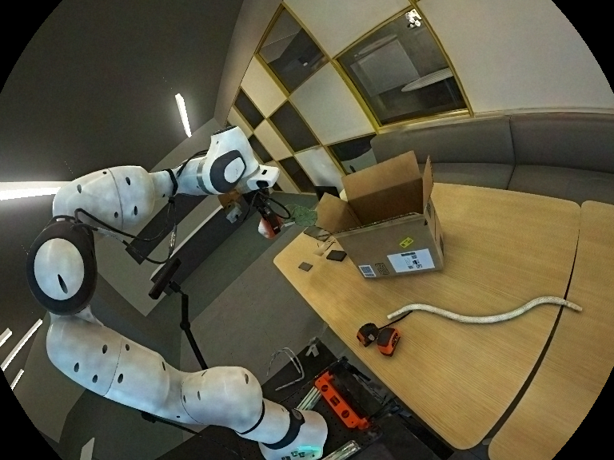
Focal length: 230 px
**The brown box at (386, 241) closer than 160 cm to the lens? Write 1 for yes and 0 for no.**
1

**Does the orange measuring tape at (388, 346) lie farther from the camera than the spirit level at (339, 409)? Write 1 for yes and 0 for no.**
1

**How much further away from here is the point at (351, 273) than the white rope at (431, 308)?**
38.5 cm

**How far off is the point at (398, 304) from whoever took this picture?**
73.1 cm

